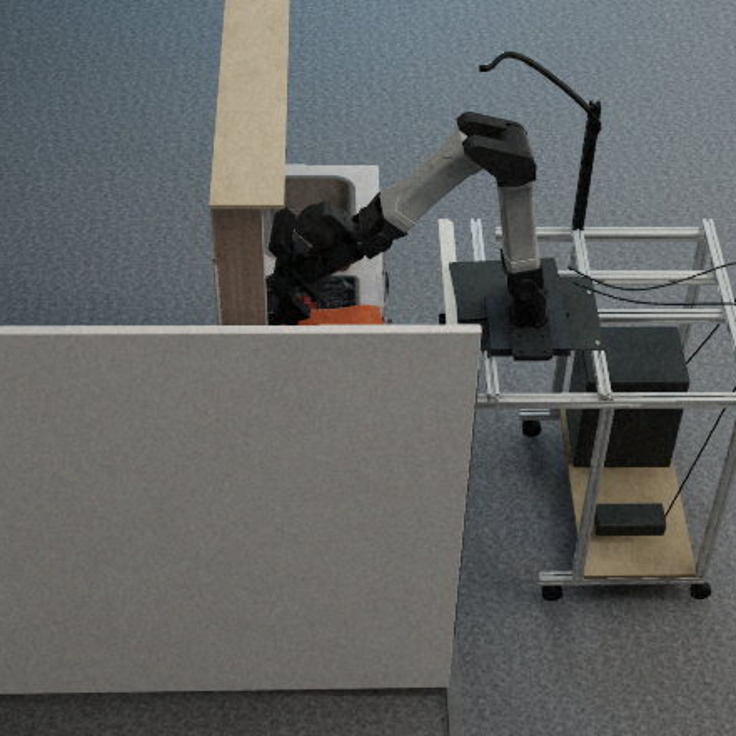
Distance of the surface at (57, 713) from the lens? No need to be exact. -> Somewhere near 2.9 m.
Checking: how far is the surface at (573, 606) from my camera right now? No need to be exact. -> About 3.1 m from the camera.
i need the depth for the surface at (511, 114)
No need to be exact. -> It's about 4.2 m away.
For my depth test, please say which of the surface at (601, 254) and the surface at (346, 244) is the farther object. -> The surface at (601, 254) sits farther back.
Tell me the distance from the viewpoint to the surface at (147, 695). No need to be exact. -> About 3.0 m.
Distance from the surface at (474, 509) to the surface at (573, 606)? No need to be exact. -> Just about 0.3 m.
